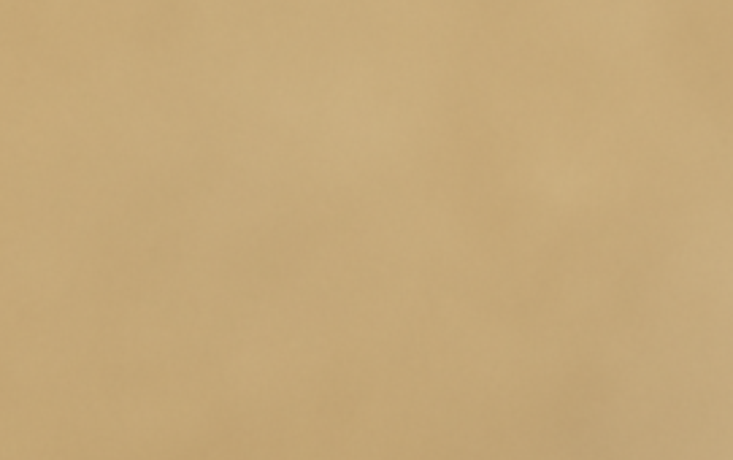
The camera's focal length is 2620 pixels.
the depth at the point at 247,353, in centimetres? 51.5 centimeters.
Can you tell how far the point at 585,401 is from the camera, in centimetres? 54.9 centimeters.
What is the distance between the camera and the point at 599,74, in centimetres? 54.5 centimeters.
